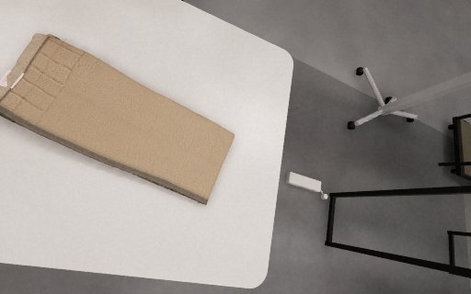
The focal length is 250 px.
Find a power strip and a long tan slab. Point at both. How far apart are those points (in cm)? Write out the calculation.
Power strip: at (291, 178), depth ~ 149.8 cm
Long tan slab: at (146, 138), depth ~ 47.0 cm
Offset across the image ~ 55.1 cm
Depth offset = 149.8 - 47.0 = 102.8 cm
Total distance = sqrt(offset across the image**2 + depth offset**2) = sqrt(55.1**2 + 102.8**2) = 116.6 cm
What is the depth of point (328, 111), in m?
1.793
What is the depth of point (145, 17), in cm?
54.4
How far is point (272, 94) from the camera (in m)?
0.633
